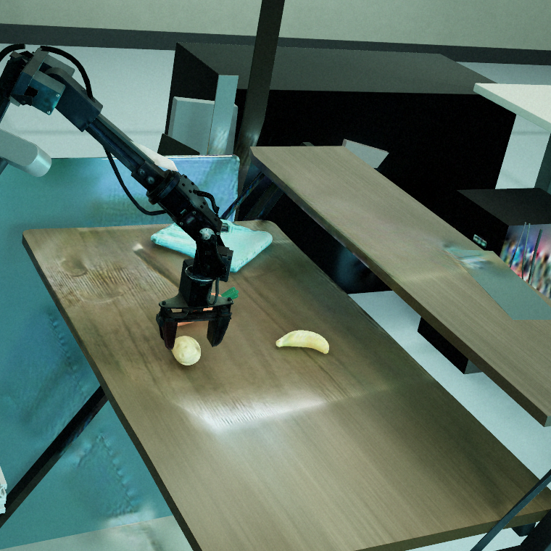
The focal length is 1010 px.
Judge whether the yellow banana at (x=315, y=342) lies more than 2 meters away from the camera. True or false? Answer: false
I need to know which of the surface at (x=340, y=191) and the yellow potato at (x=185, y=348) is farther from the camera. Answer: surface at (x=340, y=191)
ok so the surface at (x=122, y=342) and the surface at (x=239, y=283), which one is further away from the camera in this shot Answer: surface at (x=239, y=283)
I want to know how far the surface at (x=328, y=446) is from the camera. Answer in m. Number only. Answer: 1.21
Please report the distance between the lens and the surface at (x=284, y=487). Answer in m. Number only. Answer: 1.13
